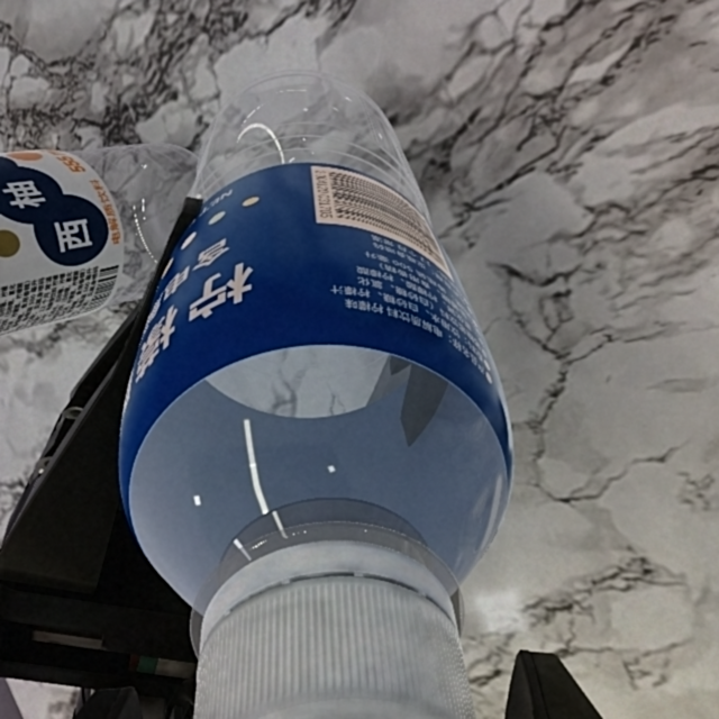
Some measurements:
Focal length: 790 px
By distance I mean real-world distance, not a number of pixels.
Going straight from point (533,245) to point (2,162) covers 20.1 cm.
The distance from the camera to the clear bottle located at (233,462) is 9.8 cm.
Out of point (28,546) and point (2,162), the one further from the camera is point (2,162).
The picture puts point (564,540) at a depth of 32.9 cm.
From point (28,546) to the clear bottle located at (233,462) it is 7.8 cm.
The estimated depth of point (360,71) from the camera is 32.0 cm.
The distance from the camera to point (349,278) comes out to 11.1 cm.
Measured from the camera, the farther of point (533,245) and point (509,475) is point (533,245).
